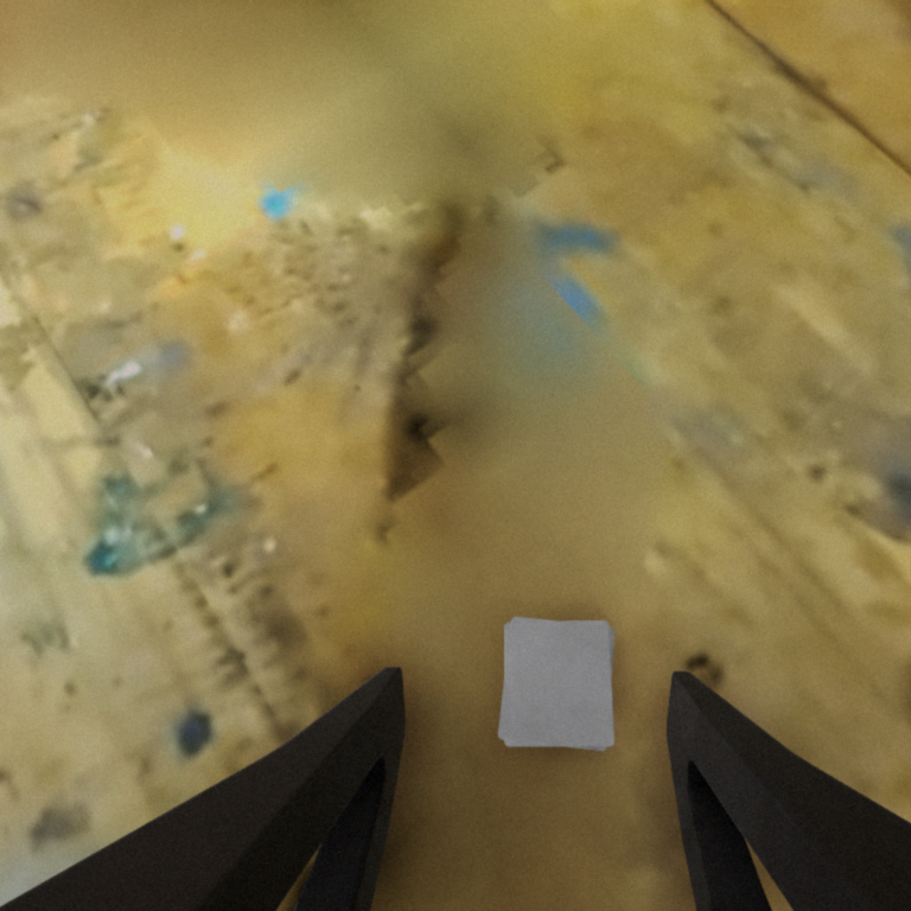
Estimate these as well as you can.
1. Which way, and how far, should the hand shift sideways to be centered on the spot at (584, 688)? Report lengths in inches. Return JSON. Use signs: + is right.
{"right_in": 0.4}
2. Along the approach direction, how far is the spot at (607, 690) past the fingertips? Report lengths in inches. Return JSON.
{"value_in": 0.4}
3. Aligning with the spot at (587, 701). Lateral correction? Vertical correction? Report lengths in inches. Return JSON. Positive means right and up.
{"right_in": 0.4, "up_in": -0.4}
